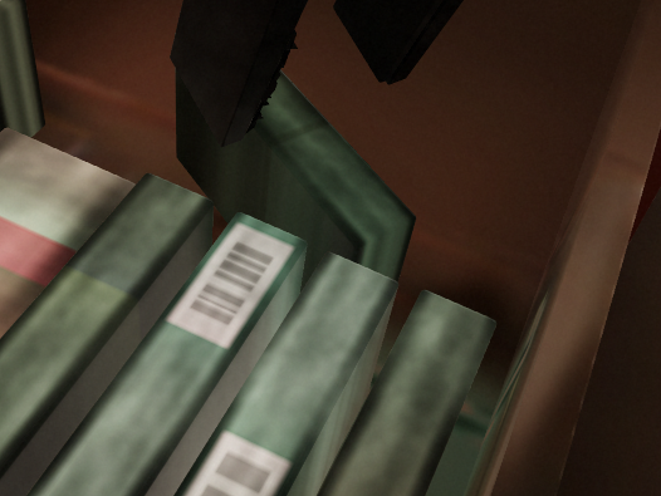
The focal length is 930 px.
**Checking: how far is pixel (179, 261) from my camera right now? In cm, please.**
Its depth is about 23.0 centimetres.

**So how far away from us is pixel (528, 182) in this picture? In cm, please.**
About 32.9 centimetres.

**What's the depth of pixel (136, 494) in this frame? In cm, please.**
Estimated at 18.6 centimetres.

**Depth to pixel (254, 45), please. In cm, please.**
The camera is 19.7 centimetres from pixel (254, 45).

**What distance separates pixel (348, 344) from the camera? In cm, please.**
21.3 centimetres.

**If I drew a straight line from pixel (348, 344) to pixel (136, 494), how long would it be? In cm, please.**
Close to 5.7 centimetres.

